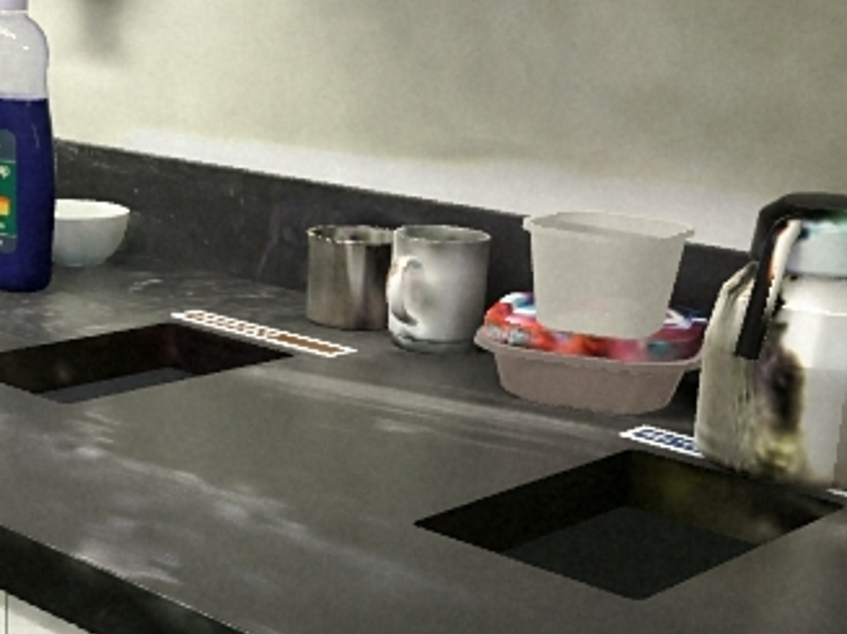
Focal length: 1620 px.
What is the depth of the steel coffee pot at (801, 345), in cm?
99.4
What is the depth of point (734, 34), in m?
1.179
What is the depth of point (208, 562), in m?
0.836
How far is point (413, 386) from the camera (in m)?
1.192
